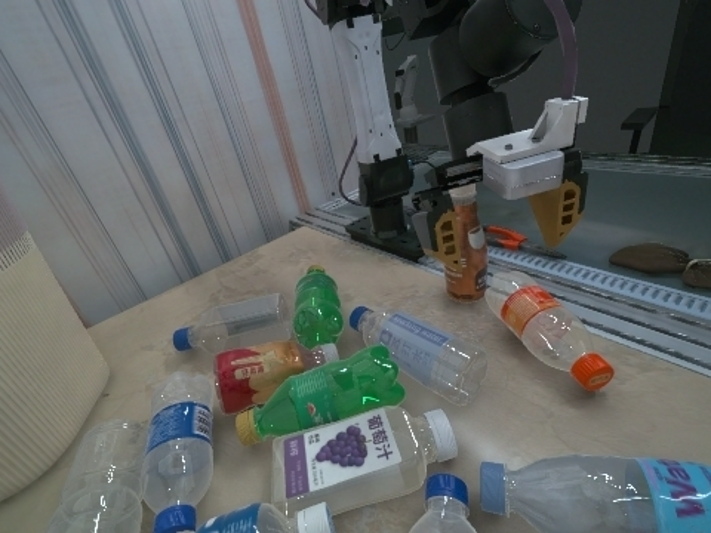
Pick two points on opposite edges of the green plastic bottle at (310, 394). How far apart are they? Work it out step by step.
Actual span ≈ 14.7 cm
Endpoints: (248, 411), (399, 371)
Span in pixels = √((399 - 248)² + (411 - 371)²) = 156 px
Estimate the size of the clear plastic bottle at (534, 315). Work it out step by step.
Actual span ≈ 13.6 cm
Endpoints: (494, 275), (581, 362)
Span in pixels = √((581 - 494)² + (362 - 275)²) = 123 px
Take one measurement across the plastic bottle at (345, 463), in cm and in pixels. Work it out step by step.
Actual span ≈ 13.8 cm
Endpoints: (271, 485), (439, 437)
Span in pixels = √((439 - 271)² + (485 - 437)²) = 175 px
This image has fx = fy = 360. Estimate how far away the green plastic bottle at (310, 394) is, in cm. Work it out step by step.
Distance from the camera = focal length × actual span / span in pixels = 360 × 14.7 / 156 = 33.9 cm
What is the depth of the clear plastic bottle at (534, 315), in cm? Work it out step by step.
Distance from the camera = focal length × actual span / span in pixels = 360 × 13.6 / 123 = 39.8 cm
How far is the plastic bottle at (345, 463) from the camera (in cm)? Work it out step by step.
Distance from the camera = focal length × actual span / span in pixels = 360 × 13.8 / 175 = 28.4 cm
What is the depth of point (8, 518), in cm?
34.4
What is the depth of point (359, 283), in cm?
58.5
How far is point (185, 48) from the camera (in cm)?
66.7
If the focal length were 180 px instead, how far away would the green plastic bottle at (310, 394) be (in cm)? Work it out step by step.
Distance from the camera = focal length × actual span / span in pixels = 180 × 14.7 / 156 = 17.0 cm
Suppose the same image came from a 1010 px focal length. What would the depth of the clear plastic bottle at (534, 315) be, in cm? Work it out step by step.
Distance from the camera = focal length × actual span / span in pixels = 1010 × 13.6 / 123 = 111.7 cm
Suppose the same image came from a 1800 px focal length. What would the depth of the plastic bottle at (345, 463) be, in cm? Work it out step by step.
Distance from the camera = focal length × actual span / span in pixels = 1800 × 13.8 / 175 = 141.9 cm
